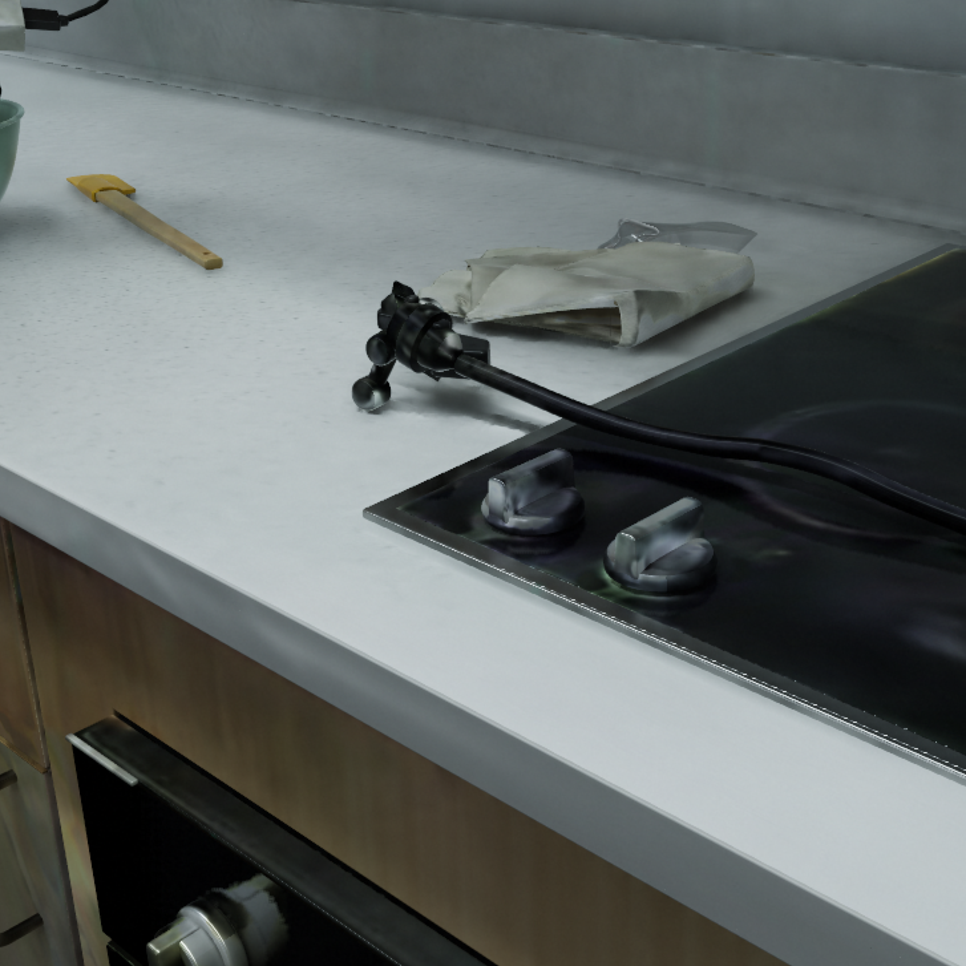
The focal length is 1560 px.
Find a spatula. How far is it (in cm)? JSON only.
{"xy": [105, 188], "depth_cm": 118.3}
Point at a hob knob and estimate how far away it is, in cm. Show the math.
Location: (552, 506)
Edges: (518, 465), (547, 534)
Span in pixels = sqrt((547 - 518)**2 + (534 - 465)**2) = 75 px
True span ~ 3.1 cm
Depth = focal length * true span / span in pixels = 1560 * 3.1 / 75 = 64.5 cm
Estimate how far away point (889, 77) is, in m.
1.05
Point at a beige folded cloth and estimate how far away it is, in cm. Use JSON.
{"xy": [528, 294], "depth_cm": 86.5}
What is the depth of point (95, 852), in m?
0.78
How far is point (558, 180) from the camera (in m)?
1.20
